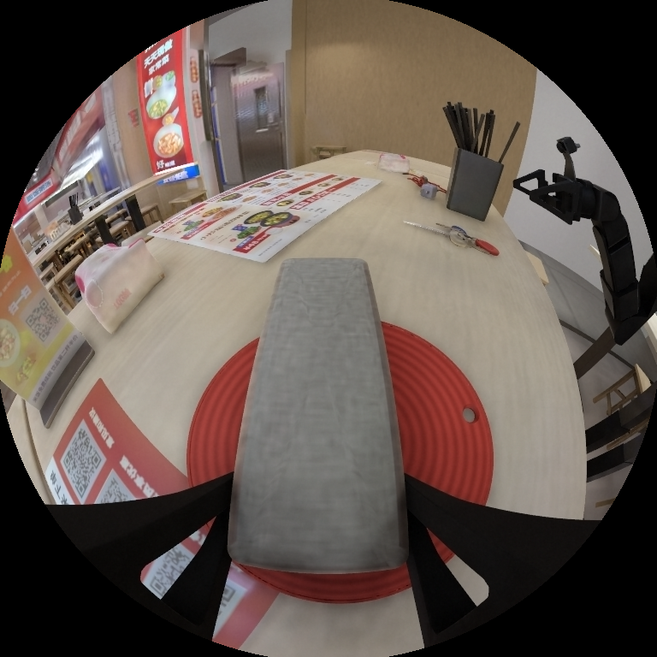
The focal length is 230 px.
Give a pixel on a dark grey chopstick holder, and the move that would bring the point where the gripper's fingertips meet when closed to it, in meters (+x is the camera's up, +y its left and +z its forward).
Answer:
(463, 198), offset (0.305, -0.257, 0.262)

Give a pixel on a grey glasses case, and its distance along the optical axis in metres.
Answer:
(327, 439), 0.071 metres

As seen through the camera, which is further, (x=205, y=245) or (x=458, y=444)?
(x=205, y=245)

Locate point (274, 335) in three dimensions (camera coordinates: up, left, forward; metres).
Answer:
(-0.003, 0.024, 0.102)

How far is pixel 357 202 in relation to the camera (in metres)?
0.342

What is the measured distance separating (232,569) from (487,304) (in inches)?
10.81

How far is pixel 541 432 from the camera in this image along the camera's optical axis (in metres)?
0.102

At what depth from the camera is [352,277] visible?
13.2 cm

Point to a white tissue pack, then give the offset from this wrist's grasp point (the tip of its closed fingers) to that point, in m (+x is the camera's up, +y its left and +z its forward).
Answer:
(113, 294), offset (0.092, 0.197, 0.074)

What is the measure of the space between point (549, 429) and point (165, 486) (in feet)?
0.842

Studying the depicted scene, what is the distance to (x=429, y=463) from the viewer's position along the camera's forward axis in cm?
9.8

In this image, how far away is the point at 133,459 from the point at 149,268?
184mm

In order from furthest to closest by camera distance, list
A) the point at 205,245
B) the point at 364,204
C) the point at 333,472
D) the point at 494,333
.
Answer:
1. the point at 364,204
2. the point at 205,245
3. the point at 494,333
4. the point at 333,472

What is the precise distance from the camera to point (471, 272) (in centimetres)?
21.9

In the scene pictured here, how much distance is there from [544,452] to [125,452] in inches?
11.09

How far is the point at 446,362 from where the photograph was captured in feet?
0.459

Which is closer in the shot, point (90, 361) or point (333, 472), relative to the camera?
point (333, 472)

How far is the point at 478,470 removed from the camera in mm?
92

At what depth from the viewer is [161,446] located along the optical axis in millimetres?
100

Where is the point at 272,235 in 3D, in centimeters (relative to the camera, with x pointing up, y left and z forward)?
(11.0, 6.7, 25.3)
